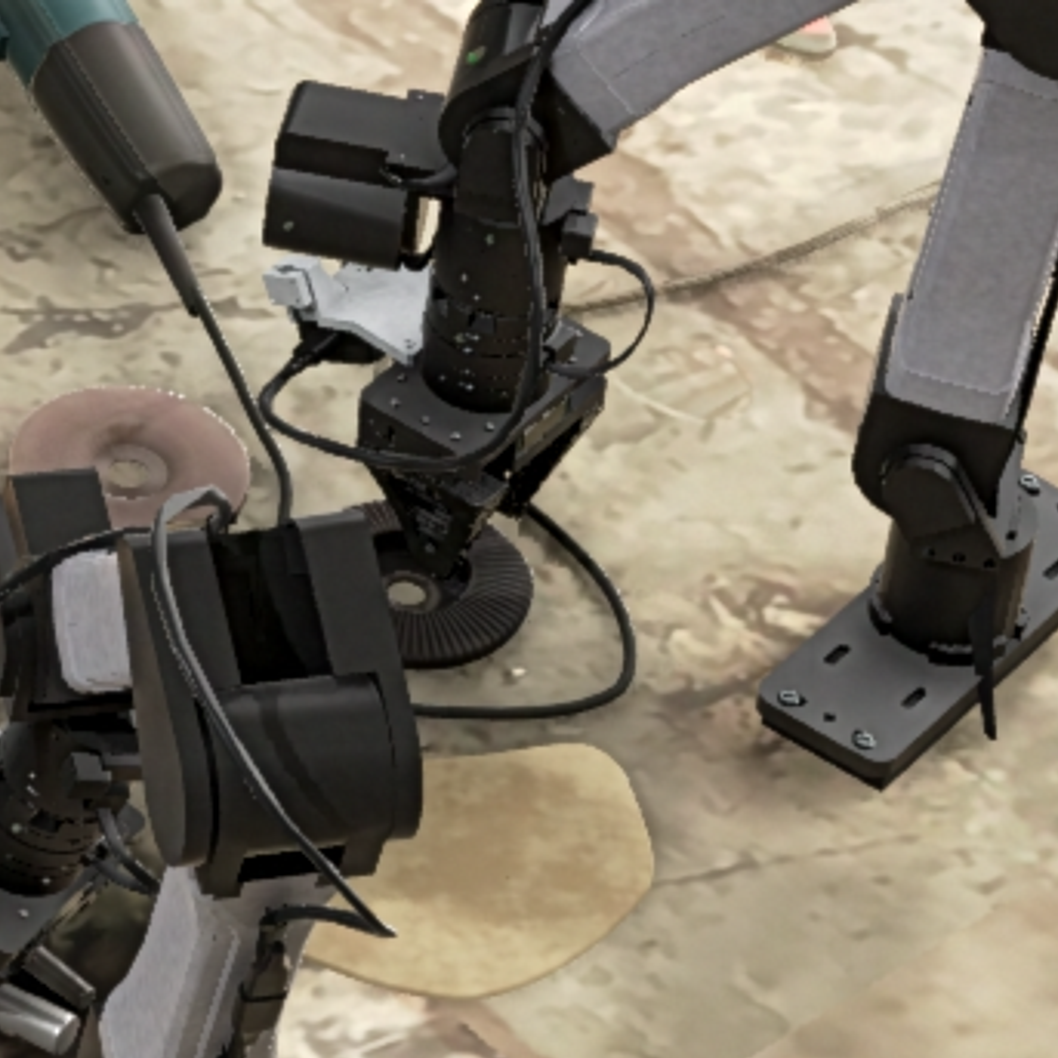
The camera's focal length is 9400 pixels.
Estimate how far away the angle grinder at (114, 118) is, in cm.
423.4
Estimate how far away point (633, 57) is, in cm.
385.1
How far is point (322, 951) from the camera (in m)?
3.91
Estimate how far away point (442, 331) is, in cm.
398.0
